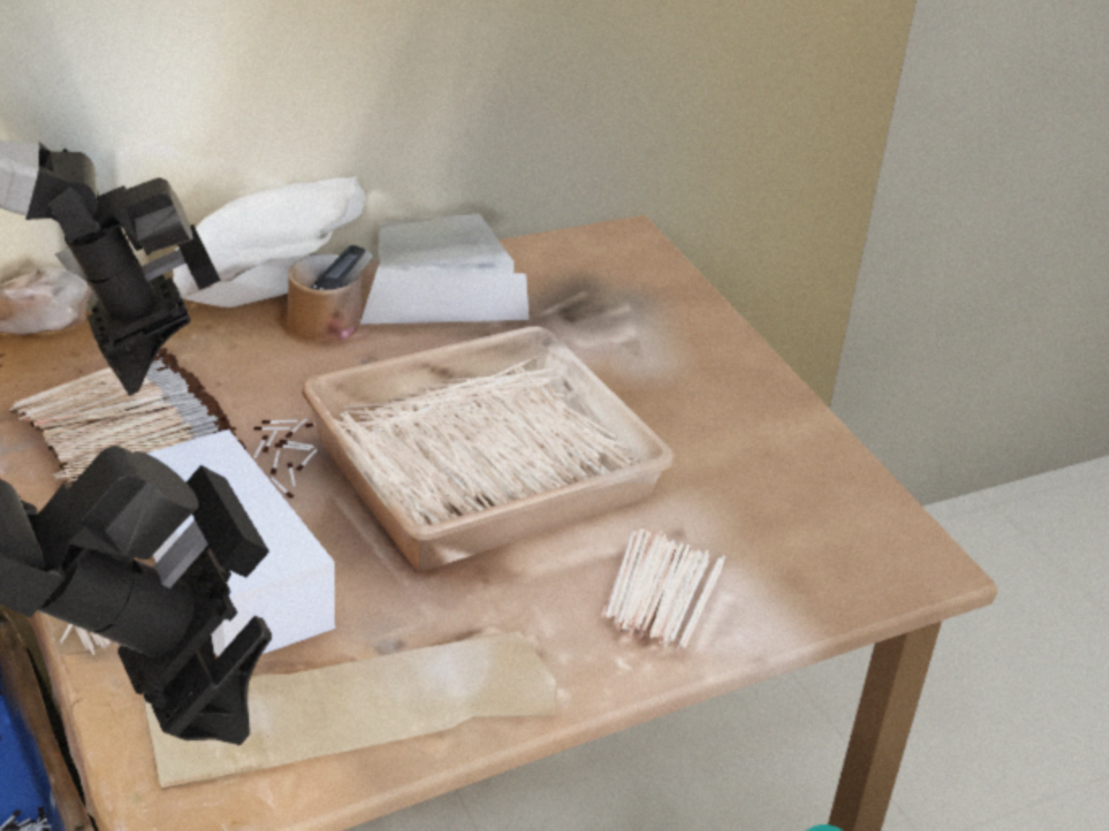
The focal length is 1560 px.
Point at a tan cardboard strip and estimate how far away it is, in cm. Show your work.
Position in the image: (351, 705)
Edge pixels: (152, 742), (546, 668)
Apparent span = sqrt((546 - 152)**2 + (742 - 668)**2) = 401 px
Actual span ~ 37.1 cm
Distance = focal length * actual span / apparent span = 1560 * 37.1 / 401 = 144.3 cm
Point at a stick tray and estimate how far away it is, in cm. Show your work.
Position in the image: (487, 480)
Edge pixels: (349, 480), (614, 393)
Apparent span = sqrt((614 - 349)**2 + (480 - 393)**2) = 279 px
Actual span ~ 32.4 cm
Distance = focal length * actual span / apparent span = 1560 * 32.4 / 279 = 181.2 cm
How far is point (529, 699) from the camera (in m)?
1.47
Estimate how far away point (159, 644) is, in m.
1.08
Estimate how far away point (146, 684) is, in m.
1.09
